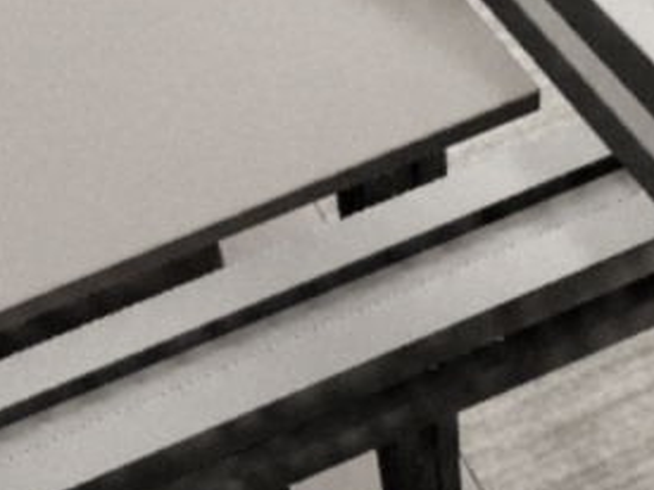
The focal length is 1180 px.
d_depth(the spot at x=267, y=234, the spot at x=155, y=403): 570 millimetres
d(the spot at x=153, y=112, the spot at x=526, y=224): 74 millimetres
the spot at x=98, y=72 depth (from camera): 239 millimetres
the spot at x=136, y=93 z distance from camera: 234 millimetres
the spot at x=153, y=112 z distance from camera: 230 millimetres
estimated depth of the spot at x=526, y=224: 219 millimetres
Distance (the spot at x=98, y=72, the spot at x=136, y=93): 11 millimetres
